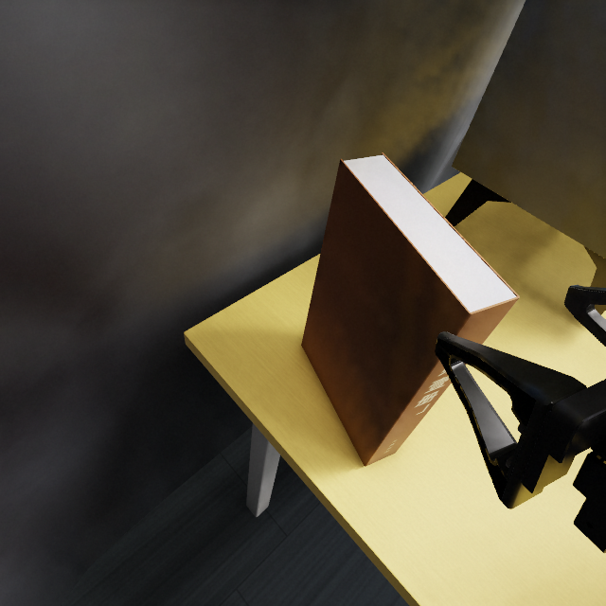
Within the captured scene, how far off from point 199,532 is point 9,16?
3.620 ft

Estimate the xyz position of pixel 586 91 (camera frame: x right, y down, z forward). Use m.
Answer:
(0.319, -0.238, 0.474)

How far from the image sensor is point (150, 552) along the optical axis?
1.011 meters

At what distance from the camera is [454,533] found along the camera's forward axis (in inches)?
16.56

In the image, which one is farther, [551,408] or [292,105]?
[292,105]

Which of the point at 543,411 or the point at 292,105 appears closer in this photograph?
the point at 543,411

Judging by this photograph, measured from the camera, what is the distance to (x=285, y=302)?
0.583 metres

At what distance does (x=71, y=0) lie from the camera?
24.4 centimetres

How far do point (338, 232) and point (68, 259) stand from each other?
23.7 centimetres

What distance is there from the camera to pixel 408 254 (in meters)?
0.286

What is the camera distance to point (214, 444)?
3.589ft

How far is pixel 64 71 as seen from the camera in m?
0.265

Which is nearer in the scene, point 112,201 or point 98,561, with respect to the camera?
point 112,201

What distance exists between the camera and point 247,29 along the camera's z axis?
0.345 meters

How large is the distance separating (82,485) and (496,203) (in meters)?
0.893

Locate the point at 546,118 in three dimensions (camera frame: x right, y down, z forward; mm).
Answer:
(299, -226, 516)

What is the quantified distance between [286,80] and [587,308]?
1.102 feet
